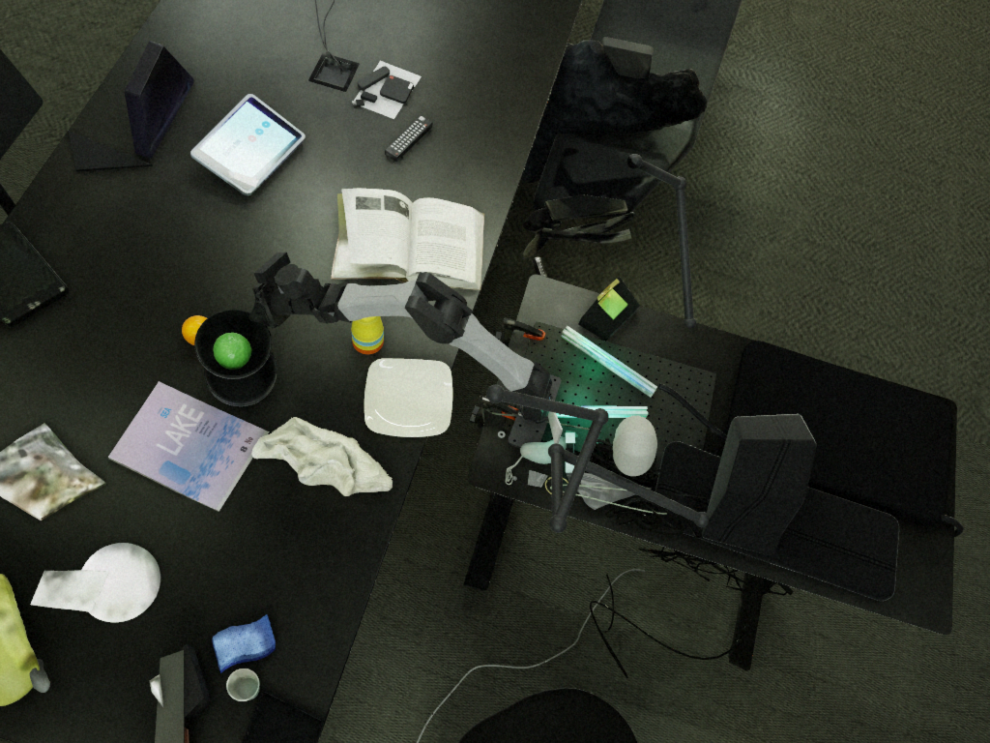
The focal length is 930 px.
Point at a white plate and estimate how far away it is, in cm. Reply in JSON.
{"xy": [391, 409], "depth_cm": 223.2}
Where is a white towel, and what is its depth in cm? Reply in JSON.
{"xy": [344, 457], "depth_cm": 209.2}
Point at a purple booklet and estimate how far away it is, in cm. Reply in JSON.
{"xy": [212, 443], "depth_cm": 214.8}
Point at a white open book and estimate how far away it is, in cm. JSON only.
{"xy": [445, 240], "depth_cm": 243.0}
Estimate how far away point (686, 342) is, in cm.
228.3
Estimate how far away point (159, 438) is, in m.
2.14
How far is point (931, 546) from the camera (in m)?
2.09
